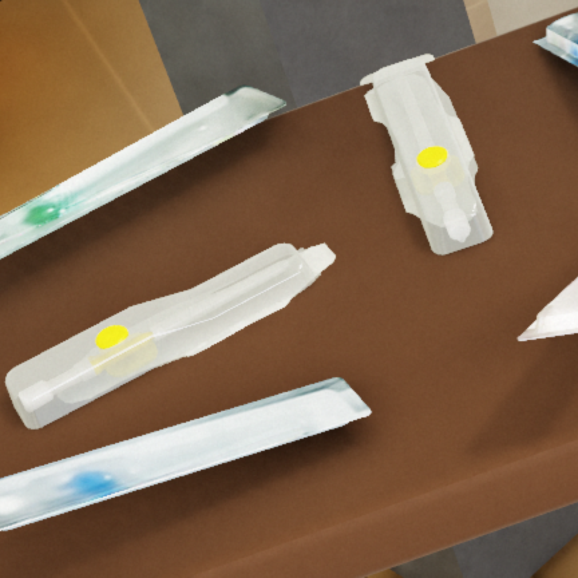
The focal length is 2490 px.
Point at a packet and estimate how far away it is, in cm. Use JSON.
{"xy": [161, 146], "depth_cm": 96.1}
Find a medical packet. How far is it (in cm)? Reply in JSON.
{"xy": [571, 39], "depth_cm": 94.4}
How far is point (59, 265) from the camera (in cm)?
95.8
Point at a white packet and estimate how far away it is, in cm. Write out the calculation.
Position in the image: (422, 137)
Opposite edges: (392, 169), (469, 141)
Size in the image = √((469 − 392)² + (169 − 141)²) = 82 px
Real size ≈ 3.1 cm
Distance from the camera = focal length × real size / size in the image = 2490 × 3.1 / 82 = 94.1 cm
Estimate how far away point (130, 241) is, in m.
0.957
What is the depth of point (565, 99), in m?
0.942
